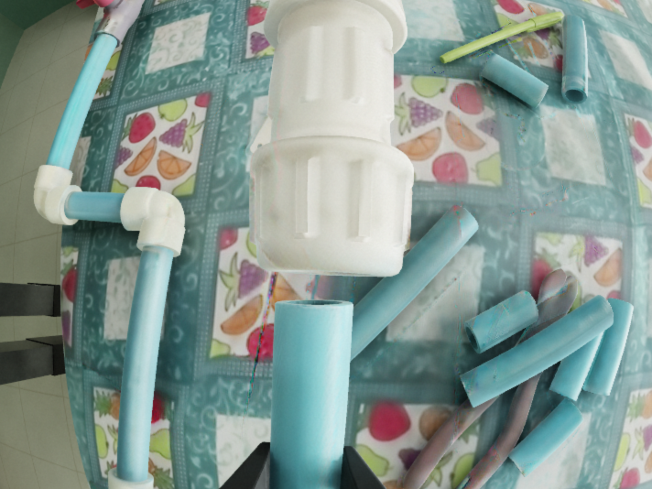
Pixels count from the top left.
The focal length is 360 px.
The TCP must translate sideways to align with the brown handled pliers at pixel (527, 396), by 0.136 m right.
The TCP must translate sideways to align with the medium blue pipe at pixel (391, 299), by 0.044 m right.
